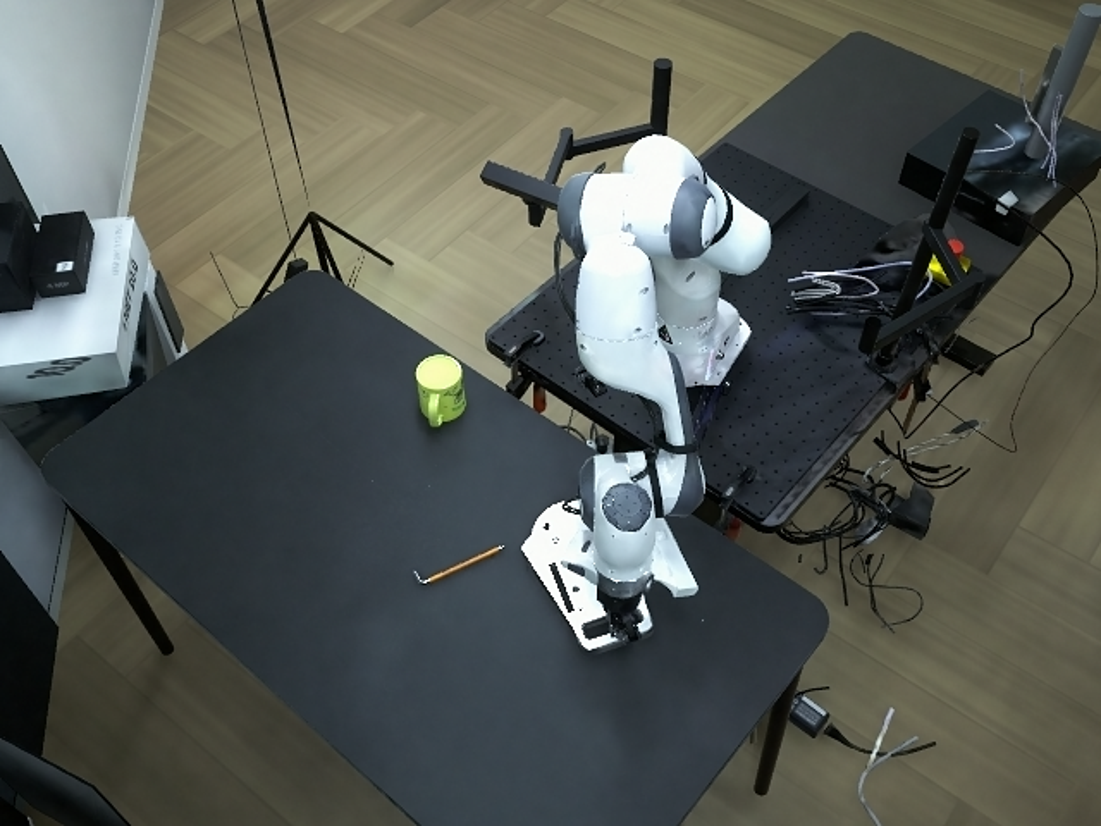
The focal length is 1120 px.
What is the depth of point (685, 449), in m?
1.57
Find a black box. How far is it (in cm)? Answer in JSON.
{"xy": [55, 267], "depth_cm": 244.8}
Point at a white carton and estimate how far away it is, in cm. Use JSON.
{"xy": [49, 336], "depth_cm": 241.4}
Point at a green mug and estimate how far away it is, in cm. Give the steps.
Position in the image: (448, 406)
Endpoints: (436, 356), (446, 421)
Size in pixels = √((446 − 436)² + (421 − 356)²) = 66 px
True size ≈ 12.3 cm
Distance from the camera = focal length × true size / size in pixels = 1120 × 12.3 / 66 = 208.7 cm
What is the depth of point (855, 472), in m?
2.93
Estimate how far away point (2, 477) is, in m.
2.49
